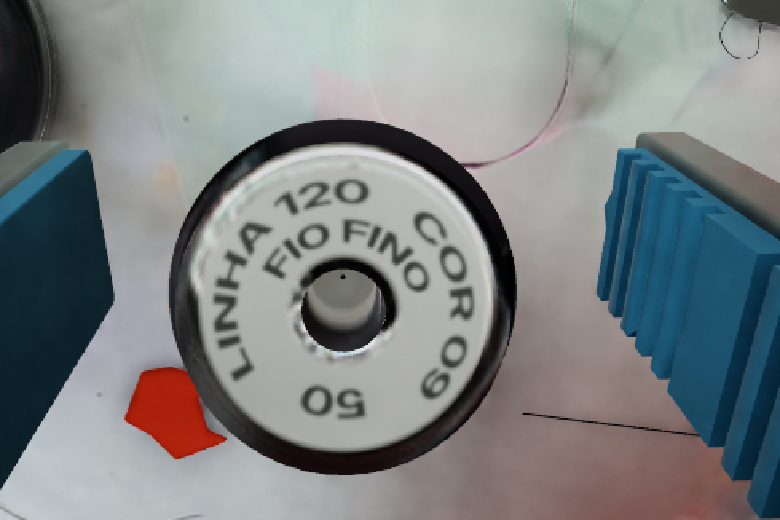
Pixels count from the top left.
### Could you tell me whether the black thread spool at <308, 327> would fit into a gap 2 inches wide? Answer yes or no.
yes

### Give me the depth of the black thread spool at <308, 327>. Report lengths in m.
around 0.063 metres

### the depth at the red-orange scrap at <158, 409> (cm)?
around 17.2 centimetres

